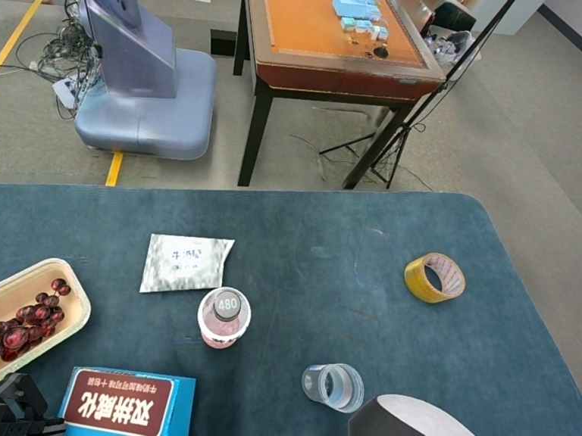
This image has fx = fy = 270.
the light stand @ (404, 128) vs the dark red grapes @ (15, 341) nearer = the dark red grapes
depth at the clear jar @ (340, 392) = 429 millimeters
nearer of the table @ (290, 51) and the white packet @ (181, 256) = the white packet
